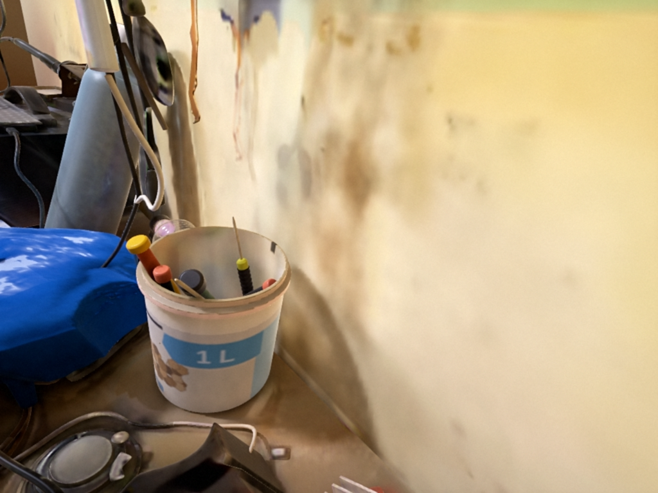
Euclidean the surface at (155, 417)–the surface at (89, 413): 5 cm
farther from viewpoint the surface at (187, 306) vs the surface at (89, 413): The surface at (89, 413)
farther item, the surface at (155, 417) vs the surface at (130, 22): The surface at (155, 417)
